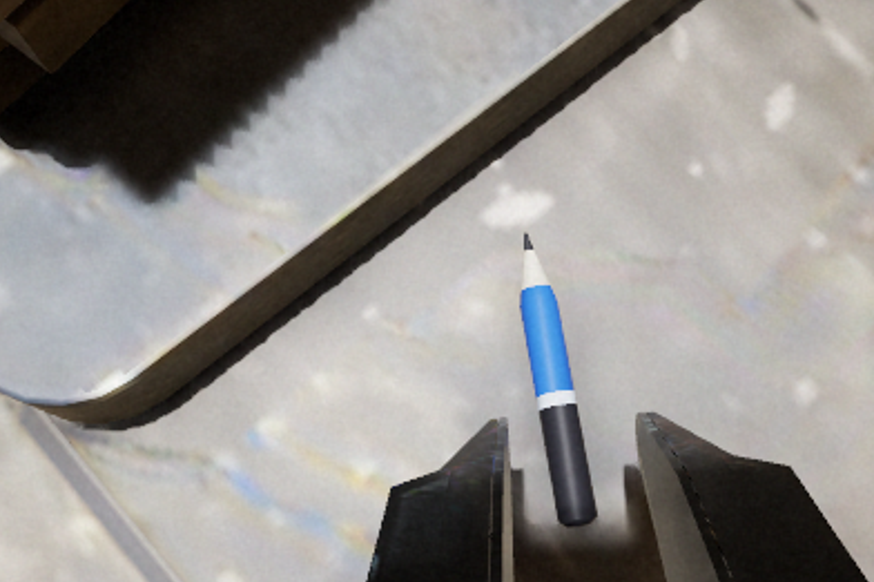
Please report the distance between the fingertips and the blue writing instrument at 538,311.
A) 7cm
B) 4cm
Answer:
B) 4cm
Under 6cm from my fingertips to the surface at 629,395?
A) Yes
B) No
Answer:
A) Yes
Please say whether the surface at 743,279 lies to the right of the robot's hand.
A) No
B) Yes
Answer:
B) Yes
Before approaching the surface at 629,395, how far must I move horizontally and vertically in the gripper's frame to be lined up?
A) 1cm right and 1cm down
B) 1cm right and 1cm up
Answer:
A) 1cm right and 1cm down
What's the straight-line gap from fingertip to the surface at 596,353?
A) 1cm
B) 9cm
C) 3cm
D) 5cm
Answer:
D) 5cm
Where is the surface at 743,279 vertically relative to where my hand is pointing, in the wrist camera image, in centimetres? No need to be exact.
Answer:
1cm up
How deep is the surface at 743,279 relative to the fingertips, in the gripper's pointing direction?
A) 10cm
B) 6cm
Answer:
B) 6cm
